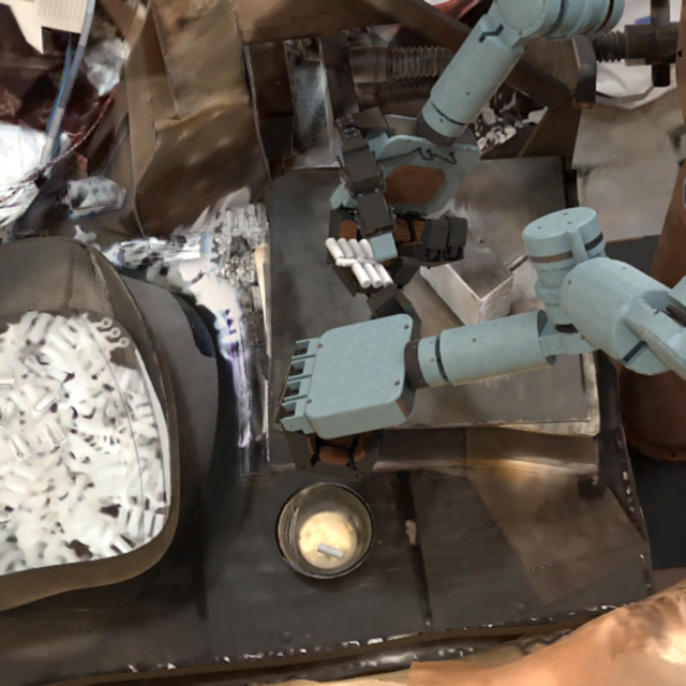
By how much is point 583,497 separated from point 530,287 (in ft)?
0.737

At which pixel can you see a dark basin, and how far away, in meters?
(42,282), 2.010 meters

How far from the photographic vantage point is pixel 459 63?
5.541 ft

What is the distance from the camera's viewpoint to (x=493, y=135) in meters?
2.067

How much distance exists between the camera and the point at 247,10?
175.8 centimetres

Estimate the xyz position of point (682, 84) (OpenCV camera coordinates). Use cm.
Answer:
(32.5, -24.8, 185.6)

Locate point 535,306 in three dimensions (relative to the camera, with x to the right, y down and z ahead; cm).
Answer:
(19.7, -3.8, 198.5)

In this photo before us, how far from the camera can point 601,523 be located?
199.4 centimetres

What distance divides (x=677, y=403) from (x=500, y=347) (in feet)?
2.749

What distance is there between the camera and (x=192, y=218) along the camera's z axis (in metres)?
2.101

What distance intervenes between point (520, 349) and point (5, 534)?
0.640 meters

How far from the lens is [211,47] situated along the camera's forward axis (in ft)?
5.938

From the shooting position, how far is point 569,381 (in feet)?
6.408

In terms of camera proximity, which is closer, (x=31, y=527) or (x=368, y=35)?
(x=31, y=527)

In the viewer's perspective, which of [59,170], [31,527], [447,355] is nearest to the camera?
[447,355]

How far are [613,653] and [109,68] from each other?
91.2cm

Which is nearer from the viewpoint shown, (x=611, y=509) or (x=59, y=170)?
(x=611, y=509)

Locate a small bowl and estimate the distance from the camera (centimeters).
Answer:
(307, 530), 199.6 centimeters

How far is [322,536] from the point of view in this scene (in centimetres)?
199.3

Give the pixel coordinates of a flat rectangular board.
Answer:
(556,428)
